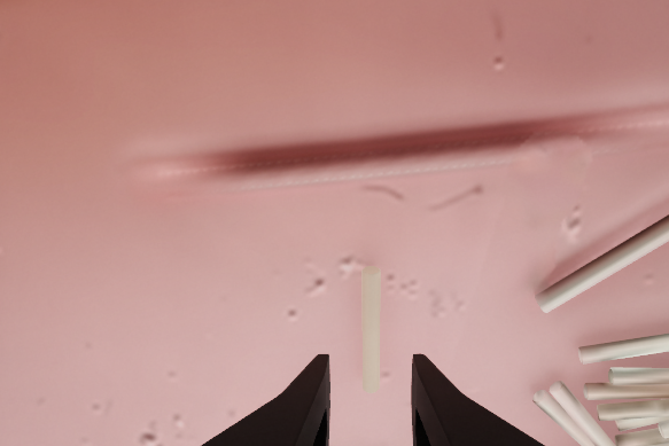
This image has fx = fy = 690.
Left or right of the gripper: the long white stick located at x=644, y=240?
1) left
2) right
2
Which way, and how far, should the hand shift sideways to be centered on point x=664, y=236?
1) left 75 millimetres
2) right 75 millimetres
2
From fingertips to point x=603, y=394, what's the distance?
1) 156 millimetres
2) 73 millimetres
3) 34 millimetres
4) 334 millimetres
2
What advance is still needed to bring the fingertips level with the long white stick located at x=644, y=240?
17 millimetres
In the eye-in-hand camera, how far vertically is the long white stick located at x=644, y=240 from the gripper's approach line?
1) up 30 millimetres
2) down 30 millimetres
1
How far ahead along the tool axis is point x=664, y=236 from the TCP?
16 millimetres
